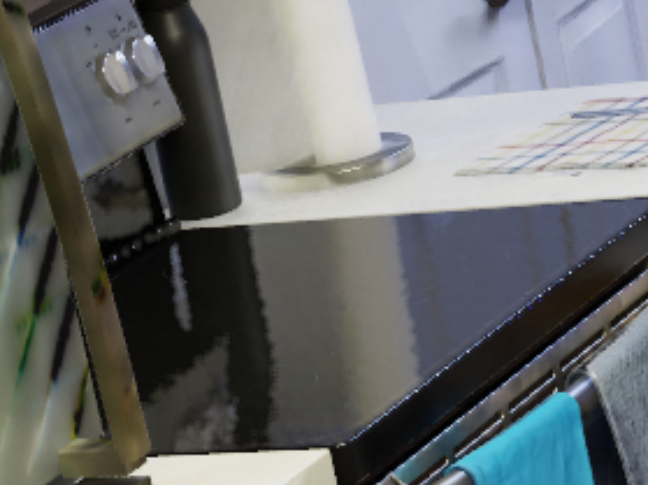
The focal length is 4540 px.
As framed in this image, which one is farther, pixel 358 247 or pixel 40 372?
pixel 358 247

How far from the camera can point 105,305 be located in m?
3.17

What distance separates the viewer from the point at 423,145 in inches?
197.03

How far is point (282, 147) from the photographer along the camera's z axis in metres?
4.93

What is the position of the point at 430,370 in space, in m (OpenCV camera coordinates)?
(0.097, 0.116, 4.124)

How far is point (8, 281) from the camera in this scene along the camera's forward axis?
10.407ft

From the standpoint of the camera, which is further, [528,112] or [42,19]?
[528,112]

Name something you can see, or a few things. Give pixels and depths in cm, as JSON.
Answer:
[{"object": "white paper towel roll", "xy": [393, 154], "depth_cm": 490.6}]

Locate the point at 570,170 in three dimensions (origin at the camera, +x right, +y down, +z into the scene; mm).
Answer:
(258, -75, 4750)

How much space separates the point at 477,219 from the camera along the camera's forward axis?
463.0 centimetres

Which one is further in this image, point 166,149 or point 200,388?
point 166,149

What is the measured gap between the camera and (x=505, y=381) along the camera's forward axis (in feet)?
13.86

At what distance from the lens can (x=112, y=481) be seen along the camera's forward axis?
126.80 inches

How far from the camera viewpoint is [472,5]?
18.511ft

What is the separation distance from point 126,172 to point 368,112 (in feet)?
0.99

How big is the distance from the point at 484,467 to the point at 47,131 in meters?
1.01

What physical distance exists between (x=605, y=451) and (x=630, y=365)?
88 millimetres

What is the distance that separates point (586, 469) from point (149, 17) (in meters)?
0.89
